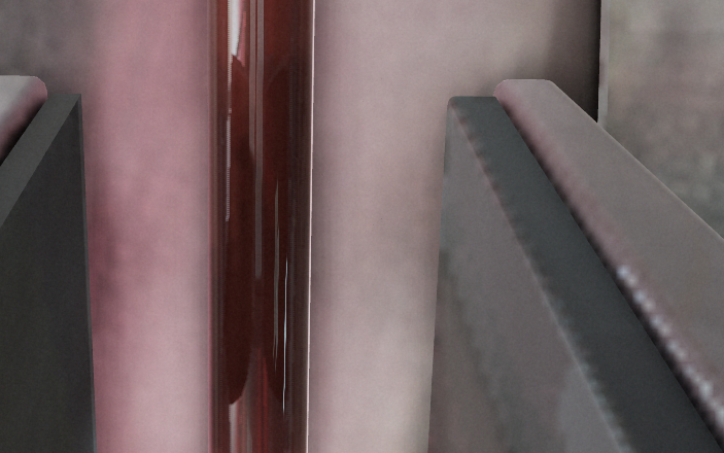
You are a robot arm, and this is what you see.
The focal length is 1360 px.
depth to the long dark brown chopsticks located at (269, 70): 98 mm
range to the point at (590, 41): 116 mm
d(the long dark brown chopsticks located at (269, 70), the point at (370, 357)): 32 mm
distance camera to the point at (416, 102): 116 mm
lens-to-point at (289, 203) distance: 100 mm
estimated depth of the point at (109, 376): 118 mm
